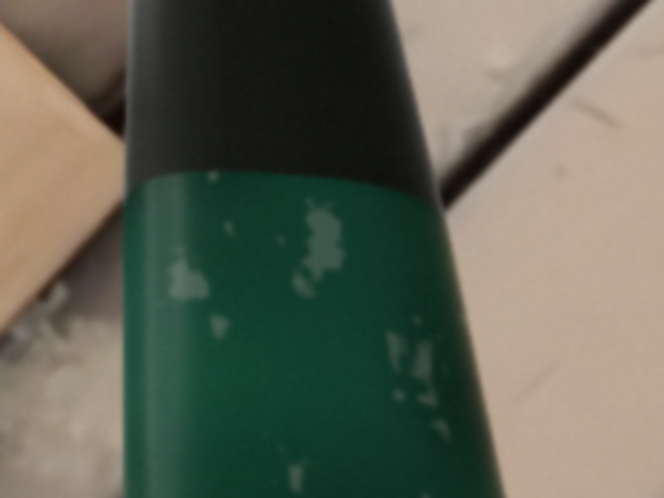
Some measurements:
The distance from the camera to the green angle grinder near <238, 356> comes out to 14.3 cm.
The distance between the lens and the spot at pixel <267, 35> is 16.7 cm.
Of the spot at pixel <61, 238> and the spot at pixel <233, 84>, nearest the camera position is the spot at pixel <233, 84>.
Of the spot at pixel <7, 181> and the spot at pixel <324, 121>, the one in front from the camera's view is the spot at pixel <324, 121>.
